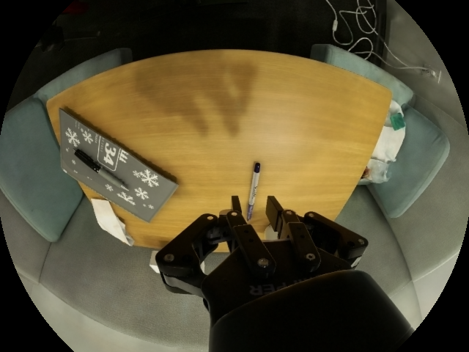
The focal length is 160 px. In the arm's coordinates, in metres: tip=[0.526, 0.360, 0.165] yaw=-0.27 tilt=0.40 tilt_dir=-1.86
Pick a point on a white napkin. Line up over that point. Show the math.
White napkin: at (105, 209)
Spot straight below the gripper: (244, 155)
Gap right in the image: about -0.321 m
Gap up in the image: about -0.148 m
Image right, in the arm's axes = (cos(yaw), sin(yaw)) = (cos(-0.27), sin(-0.27)) = (0.964, -0.267)
Image up, in the arm's axes = (-sin(yaw), cos(yaw)) = (0.267, 0.964)
Move = gap right * image right + gap up * image up = -0.321 * (0.964, -0.267) + (-0.148) * (0.267, 0.964) = (-0.349, -0.057) m
Target = tip + move = (0.526, 0.360) + (-0.349, -0.057) = (0.177, 0.303) m
Length of the move = sqrt((-0.349)^2 + (-0.057)^2) = 0.354 m
Lined up before the move (within 0.02 m)? 0.354 >= 0.02, so no
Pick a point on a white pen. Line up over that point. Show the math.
White pen: at (250, 200)
Spot straight below the gripper: (244, 155)
Gap right in the image: about 0.020 m
Gap up in the image: about -0.088 m
Image right, in the arm's axes = (cos(yaw), sin(yaw)) = (cos(-0.27), sin(-0.27)) = (0.964, -0.267)
Image up, in the arm's axes = (-sin(yaw), cos(yaw)) = (0.267, 0.964)
Move = gap right * image right + gap up * image up = 0.020 * (0.964, -0.267) + (-0.088) * (0.267, 0.964) = (-0.004, -0.090) m
Target = tip + move = (0.526, 0.360) + (-0.004, -0.090) = (0.522, 0.270) m
Length of the move = sqrt((-0.004)^2 + (-0.090)^2) = 0.090 m
Lined up before the move (within 0.02 m)? 0.090 >= 0.02, so no
